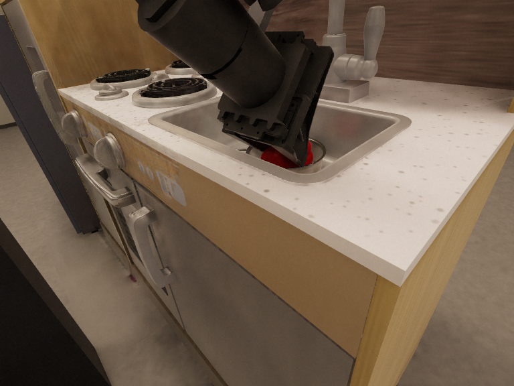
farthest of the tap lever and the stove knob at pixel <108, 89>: The stove knob
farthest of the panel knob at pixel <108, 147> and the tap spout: The panel knob
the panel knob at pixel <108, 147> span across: 3.8 cm
